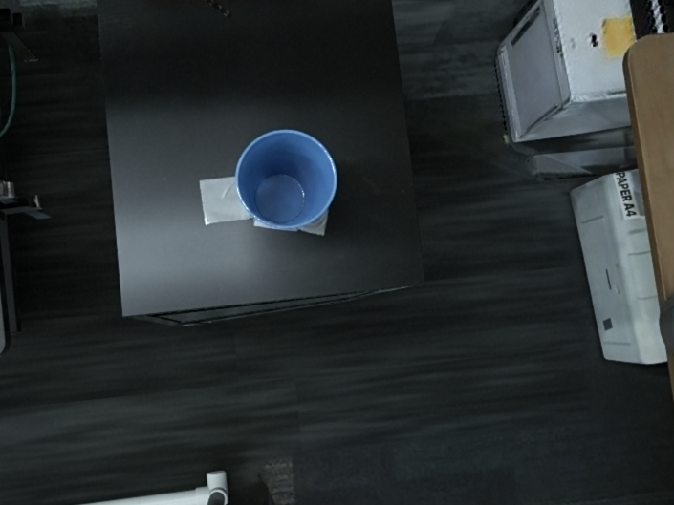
point x=131, y=73 depth value: 88.7 centimetres.
foreground pick, point x=194, y=423 vs point x=232, y=269: Point x=232, y=269.
distant one of point x=383, y=6, point x=582, y=83: Point x=582, y=83.
camera-to-point x=170, y=251 distance: 87.6 centimetres.
point x=641, y=410 camera range: 191.1 centimetres.
